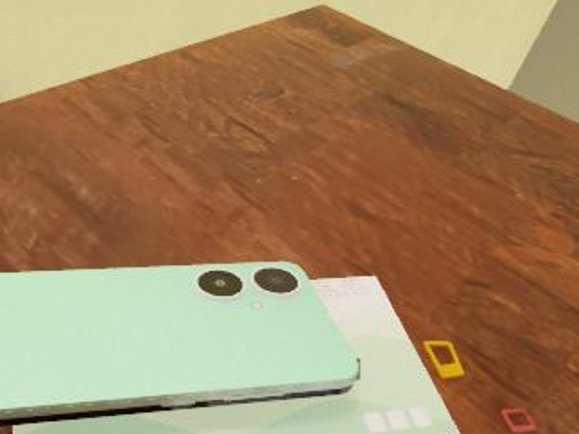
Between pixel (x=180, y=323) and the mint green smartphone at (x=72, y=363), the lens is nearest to the mint green smartphone at (x=72, y=363).
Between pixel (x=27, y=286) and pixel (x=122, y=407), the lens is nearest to pixel (x=122, y=407).
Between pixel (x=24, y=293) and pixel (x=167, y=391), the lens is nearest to pixel (x=167, y=391).
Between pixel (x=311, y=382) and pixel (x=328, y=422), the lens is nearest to pixel (x=311, y=382).
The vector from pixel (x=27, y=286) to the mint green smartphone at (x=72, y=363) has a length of 5.1 centimetres.
